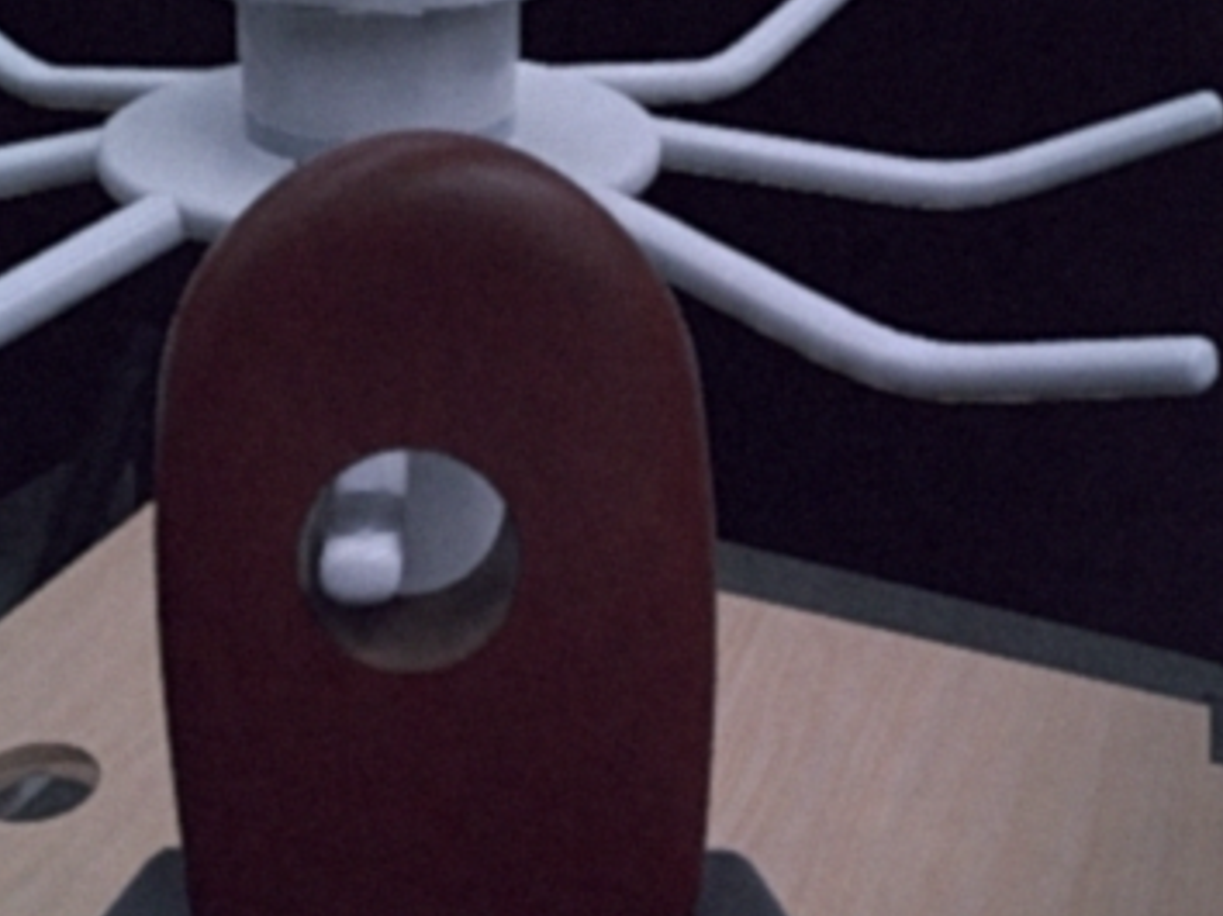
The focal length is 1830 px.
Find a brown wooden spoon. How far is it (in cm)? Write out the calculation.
Location: (481, 793)
Edges: (158, 663), (717, 663)
Apparent span = 717 - 158 = 559 px
Actual span ~ 2.4 cm
Distance from the camera = focal length * actual span / apparent span = 1830 * 2.4 / 559 = 7.9 cm
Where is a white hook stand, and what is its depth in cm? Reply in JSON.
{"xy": [326, 32], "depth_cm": 11.6}
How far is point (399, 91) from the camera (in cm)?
11.8
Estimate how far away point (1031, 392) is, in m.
0.099
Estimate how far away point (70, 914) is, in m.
0.649
